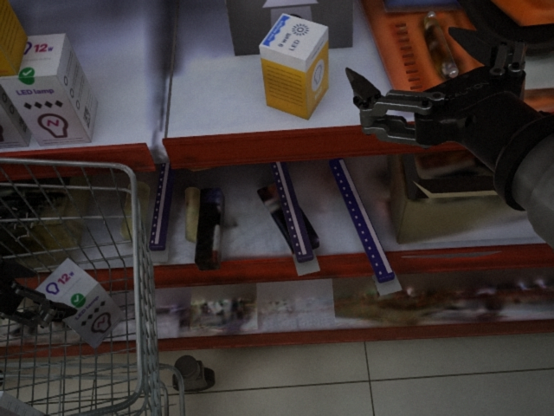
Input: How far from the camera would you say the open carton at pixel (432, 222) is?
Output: The depth is 38.4 in.
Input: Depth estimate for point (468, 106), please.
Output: About 17.8 in.
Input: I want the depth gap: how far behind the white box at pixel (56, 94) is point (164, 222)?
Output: 14.6 in behind.
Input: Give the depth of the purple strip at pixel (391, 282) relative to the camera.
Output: 38.5 in or so.
